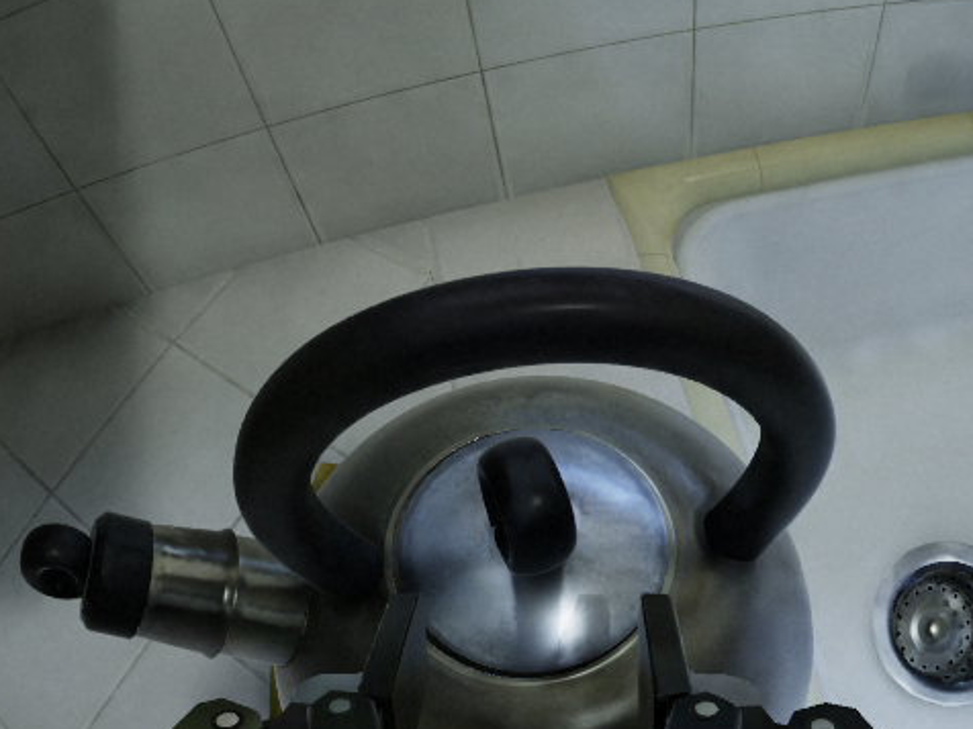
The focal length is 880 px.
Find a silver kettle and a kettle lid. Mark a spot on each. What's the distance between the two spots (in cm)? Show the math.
Silver kettle: pixel (328, 613), depth ≈ 23.5 cm
Kettle lid: pixel (536, 578), depth ≈ 22.3 cm
Gap in the image plane ≈ 6.0 cm
Depth gap = 23.5 - 22.3 = 1.2 cm
Straight-line distance = √(gap in the image plane² + depth gap²) = √(6.0² + 1.2²) = 6.1 cm
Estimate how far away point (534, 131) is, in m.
0.451
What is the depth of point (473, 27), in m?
0.385
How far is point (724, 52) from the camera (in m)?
0.430
